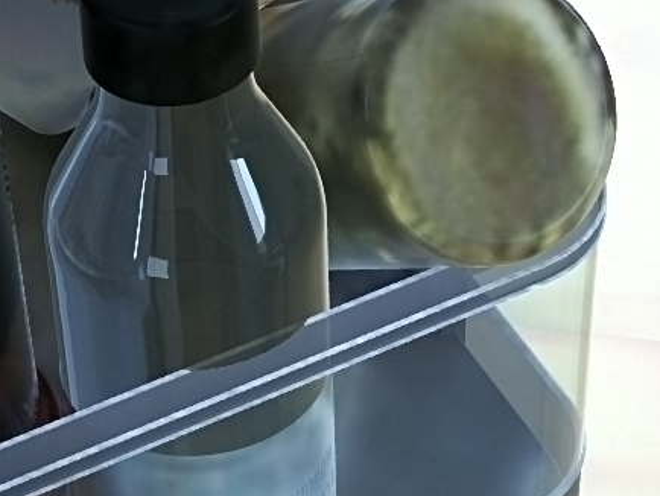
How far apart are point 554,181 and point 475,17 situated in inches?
1.35

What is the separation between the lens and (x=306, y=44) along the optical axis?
0.515 metres

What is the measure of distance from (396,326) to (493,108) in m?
0.044

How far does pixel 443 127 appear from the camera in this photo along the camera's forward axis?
0.492 metres

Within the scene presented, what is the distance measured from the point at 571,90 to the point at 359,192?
4.5 centimetres

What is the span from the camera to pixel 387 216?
492 millimetres

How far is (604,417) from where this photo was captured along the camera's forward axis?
1.861 metres

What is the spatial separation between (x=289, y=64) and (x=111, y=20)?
7.0 cm

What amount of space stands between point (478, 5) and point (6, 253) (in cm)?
9.7

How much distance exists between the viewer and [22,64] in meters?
0.615

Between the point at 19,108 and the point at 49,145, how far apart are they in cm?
1.8

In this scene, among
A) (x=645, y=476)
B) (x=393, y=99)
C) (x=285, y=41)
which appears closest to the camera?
(x=393, y=99)

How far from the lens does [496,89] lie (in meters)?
0.497

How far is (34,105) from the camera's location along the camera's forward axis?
645 millimetres

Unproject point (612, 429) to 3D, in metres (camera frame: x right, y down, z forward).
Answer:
(0.193, 0.124, 1.852)

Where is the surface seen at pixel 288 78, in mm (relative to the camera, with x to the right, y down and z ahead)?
(-8, -32, 515)

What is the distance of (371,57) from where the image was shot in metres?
0.488

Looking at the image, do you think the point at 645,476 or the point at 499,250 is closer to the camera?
the point at 499,250

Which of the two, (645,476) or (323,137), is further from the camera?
(645,476)

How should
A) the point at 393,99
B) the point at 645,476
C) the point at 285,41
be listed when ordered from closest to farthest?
the point at 393,99 → the point at 285,41 → the point at 645,476

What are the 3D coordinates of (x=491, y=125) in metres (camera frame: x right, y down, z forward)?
(0.030, -0.022, 0.497)

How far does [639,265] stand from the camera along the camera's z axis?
1970 millimetres
